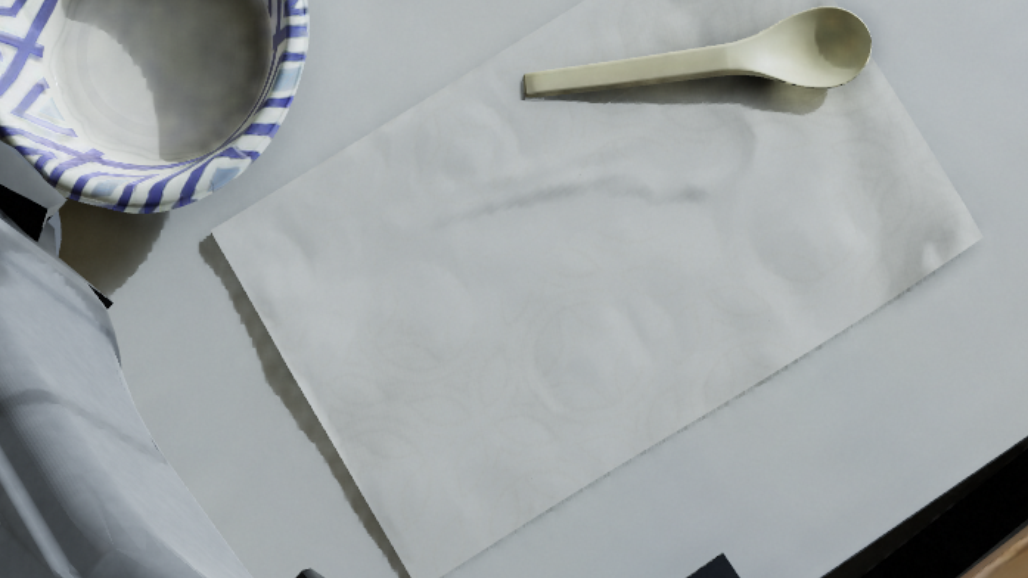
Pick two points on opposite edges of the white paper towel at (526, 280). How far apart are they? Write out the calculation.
Actual size ≈ 28.2 cm
Edge pixels: (314, 411), (876, 64)
Apparent size = √((876 - 314)² + (411 - 64)²) = 660 px
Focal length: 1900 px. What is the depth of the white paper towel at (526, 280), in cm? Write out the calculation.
Distance from the camera = focal length × actual size / apparent size = 1900 × 28.2 / 660 = 81.2 cm
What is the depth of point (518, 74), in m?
0.829
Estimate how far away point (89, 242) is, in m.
0.836
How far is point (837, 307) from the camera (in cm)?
80.1
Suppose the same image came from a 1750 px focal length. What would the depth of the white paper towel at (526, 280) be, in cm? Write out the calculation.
Distance from the camera = focal length × actual size / apparent size = 1750 × 28.2 / 660 = 74.8 cm
